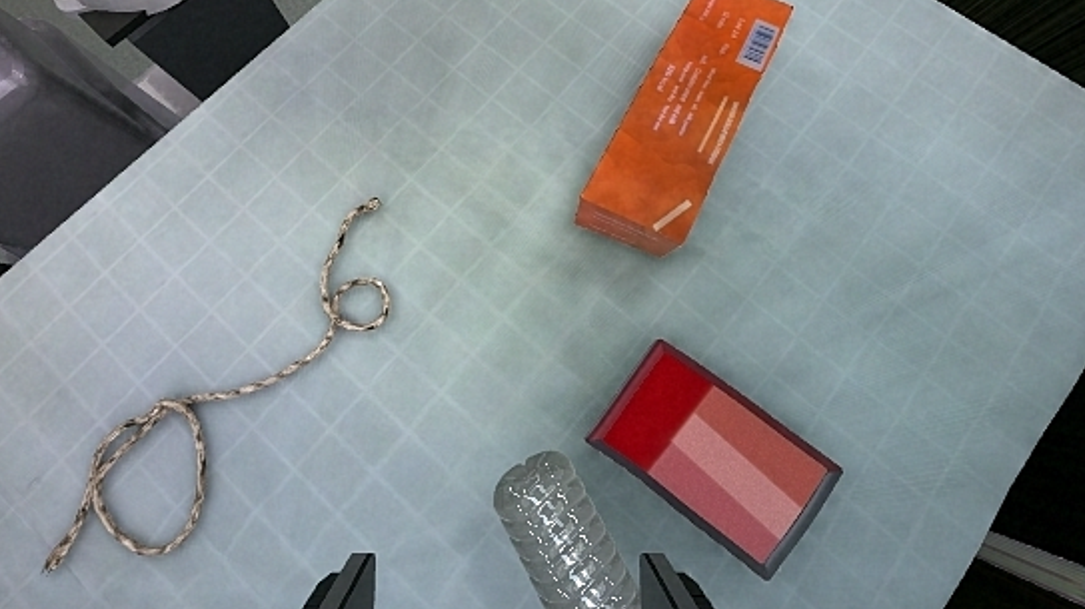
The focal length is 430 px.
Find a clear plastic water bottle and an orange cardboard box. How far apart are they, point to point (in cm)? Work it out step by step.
Clear plastic water bottle: pixel (582, 588), depth ~ 25.7 cm
Orange cardboard box: pixel (658, 194), depth ~ 32.3 cm
Difference in the image plane ~ 25.4 cm
Depth difference = 32.3 - 25.7 = 6.6 cm
Distance = sqrt(difference in the image plane**2 + depth difference**2) = sqrt(25.4**2 + 6.6**2) = 26.2 cm
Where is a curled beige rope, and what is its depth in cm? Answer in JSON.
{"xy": [88, 498], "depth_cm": 32.2}
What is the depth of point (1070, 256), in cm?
35.7
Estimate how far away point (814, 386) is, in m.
0.337
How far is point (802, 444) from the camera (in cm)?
28.3
